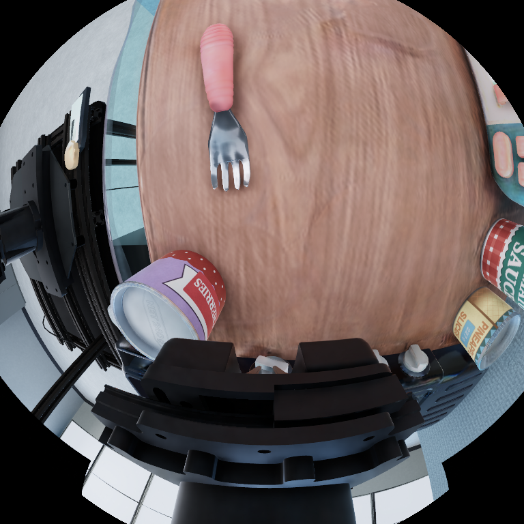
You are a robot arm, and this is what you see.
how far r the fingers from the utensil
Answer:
21.4cm
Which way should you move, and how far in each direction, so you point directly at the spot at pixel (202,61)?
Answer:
left by 4.2cm, then up by 22.3cm
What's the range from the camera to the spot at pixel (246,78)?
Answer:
9.3cm
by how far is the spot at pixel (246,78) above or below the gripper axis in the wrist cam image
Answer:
up by 21.1cm
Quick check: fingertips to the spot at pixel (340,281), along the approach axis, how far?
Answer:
1.9cm
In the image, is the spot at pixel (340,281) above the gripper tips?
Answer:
yes
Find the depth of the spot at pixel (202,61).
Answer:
8.0cm
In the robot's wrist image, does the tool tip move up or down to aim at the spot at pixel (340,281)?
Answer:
up
